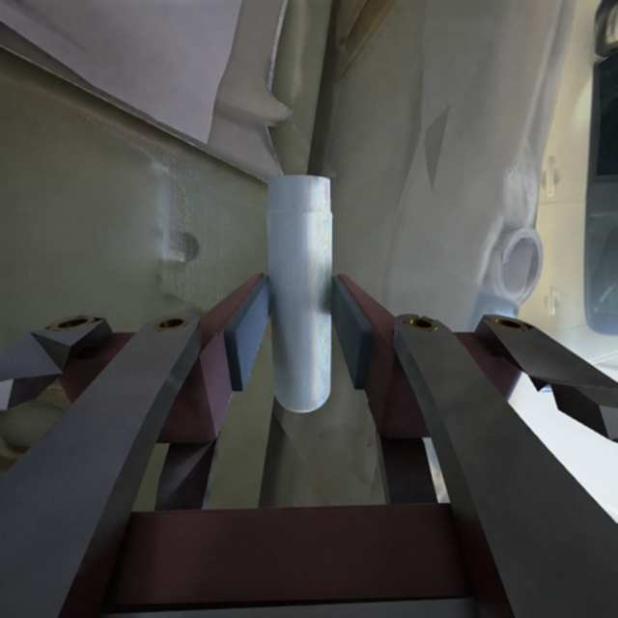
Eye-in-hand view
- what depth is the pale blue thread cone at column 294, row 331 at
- 4.1 inches.
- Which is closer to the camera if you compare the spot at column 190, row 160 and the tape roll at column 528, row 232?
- The tape roll at column 528, row 232 is nearer.
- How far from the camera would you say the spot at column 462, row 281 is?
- About 4.9 inches.
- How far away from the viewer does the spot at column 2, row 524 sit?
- The spot at column 2, row 524 sits about 0.5 inches away.
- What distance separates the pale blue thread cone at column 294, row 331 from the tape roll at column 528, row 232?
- It's about 6.5 inches.
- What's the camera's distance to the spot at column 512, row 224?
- About 5.7 inches from the camera.
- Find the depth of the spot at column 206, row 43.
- It's about 5.9 inches away.
